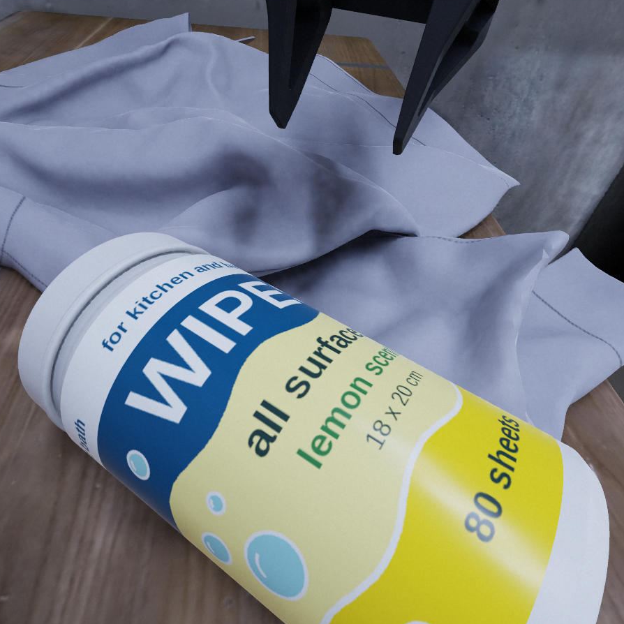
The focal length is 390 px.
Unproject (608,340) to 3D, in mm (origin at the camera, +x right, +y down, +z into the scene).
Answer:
(207, 20, 265)

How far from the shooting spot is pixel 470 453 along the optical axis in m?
0.12

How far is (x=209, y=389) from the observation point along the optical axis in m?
0.13

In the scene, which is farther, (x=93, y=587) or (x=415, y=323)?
(x=415, y=323)

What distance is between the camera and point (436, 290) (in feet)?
0.88

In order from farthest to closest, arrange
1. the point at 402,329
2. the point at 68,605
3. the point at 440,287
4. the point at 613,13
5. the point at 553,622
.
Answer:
the point at 613,13, the point at 440,287, the point at 402,329, the point at 68,605, the point at 553,622

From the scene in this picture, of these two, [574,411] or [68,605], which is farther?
[574,411]

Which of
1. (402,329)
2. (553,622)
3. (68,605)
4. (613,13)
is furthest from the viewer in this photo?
(613,13)

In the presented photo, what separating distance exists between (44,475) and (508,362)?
24.7 cm

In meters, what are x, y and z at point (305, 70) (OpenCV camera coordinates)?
(-0.002, -0.110, 0.179)

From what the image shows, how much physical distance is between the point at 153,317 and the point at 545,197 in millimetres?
1418

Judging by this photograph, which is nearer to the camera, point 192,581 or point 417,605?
point 417,605

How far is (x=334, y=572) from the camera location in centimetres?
11.0

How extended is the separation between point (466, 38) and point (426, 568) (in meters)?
0.20

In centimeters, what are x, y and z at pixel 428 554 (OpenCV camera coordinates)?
(3.2, 6.5, 10.4)

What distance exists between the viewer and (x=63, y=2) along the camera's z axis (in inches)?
32.05

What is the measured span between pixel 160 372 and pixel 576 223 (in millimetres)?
1579

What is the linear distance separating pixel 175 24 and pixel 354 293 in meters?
0.55

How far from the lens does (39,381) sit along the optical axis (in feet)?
0.53

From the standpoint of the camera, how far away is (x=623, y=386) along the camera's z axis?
1.34 metres

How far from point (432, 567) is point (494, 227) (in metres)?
0.37

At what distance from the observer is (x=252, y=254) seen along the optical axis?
0.26 m

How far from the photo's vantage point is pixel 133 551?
0.19 m
